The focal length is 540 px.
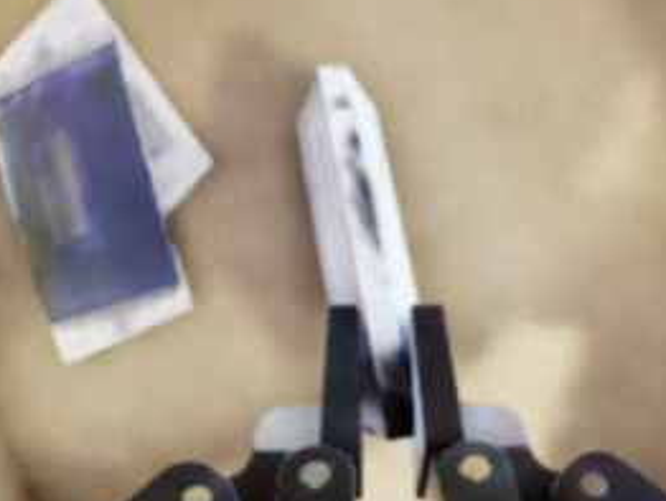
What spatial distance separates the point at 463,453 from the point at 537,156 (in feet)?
0.349

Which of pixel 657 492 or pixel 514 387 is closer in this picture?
pixel 657 492

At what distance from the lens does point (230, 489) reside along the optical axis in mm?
77

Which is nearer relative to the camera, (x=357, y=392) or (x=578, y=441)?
(x=357, y=392)

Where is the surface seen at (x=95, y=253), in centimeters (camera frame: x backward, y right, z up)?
(-15.8, -7.5, -0.3)

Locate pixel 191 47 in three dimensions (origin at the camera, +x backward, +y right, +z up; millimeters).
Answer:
(-159, -46, 64)

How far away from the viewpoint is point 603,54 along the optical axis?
6.02 inches

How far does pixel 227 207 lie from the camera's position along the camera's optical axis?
0.161 meters

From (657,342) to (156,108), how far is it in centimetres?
18.2

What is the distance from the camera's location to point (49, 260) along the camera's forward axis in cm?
15.9

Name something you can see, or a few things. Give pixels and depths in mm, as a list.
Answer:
- white box [362, 250]: 112 mm
- flat overlapping rectangles [82, 181]: 157 mm

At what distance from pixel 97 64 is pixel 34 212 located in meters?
0.053

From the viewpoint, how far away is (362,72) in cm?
15.7

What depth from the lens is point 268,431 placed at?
0.092m

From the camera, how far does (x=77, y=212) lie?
15.8 cm

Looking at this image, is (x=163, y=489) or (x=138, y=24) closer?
(x=163, y=489)

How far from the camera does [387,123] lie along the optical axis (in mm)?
158
